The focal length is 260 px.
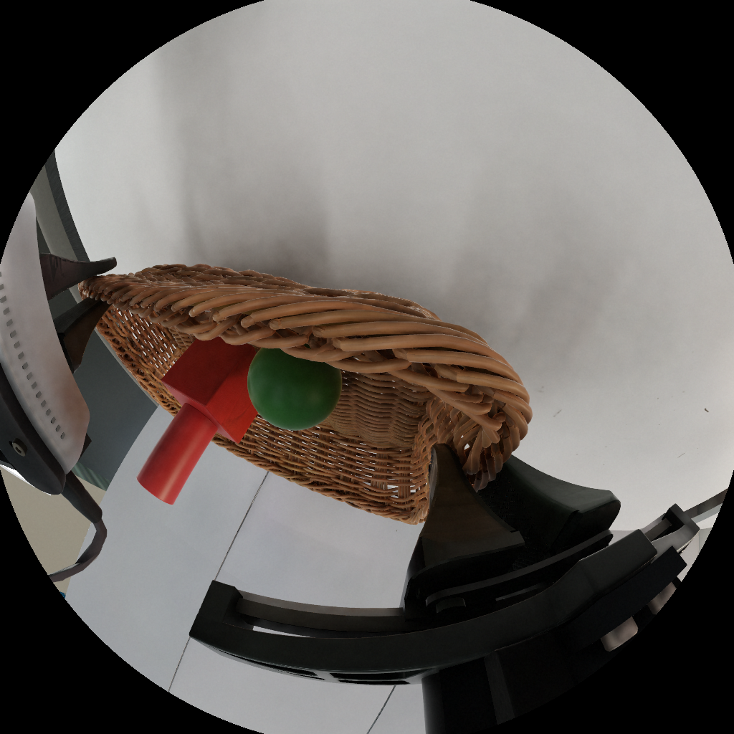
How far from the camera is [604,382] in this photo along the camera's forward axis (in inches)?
5.39

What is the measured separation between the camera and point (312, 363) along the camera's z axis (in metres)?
0.103

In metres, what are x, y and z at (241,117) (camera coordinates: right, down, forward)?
(-0.072, -0.143, 0.089)

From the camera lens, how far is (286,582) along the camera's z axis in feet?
1.179

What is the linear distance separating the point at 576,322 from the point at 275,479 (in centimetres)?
55.6

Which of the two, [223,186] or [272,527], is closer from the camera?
[223,186]

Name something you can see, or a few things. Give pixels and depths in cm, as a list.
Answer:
- red cylinder (186, 454): 12.2 cm

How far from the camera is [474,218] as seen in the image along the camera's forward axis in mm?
106

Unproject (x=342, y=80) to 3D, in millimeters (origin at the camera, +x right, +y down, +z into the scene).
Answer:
(-11, -132, 69)

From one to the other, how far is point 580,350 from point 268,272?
224 millimetres

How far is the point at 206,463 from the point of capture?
496 mm

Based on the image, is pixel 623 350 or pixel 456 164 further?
pixel 623 350

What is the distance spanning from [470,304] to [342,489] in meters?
0.167

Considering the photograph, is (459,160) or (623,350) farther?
(623,350)

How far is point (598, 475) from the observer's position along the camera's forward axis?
22.1 cm

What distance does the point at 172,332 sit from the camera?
197 millimetres

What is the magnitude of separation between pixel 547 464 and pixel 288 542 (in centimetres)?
45.9

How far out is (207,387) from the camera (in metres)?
0.129
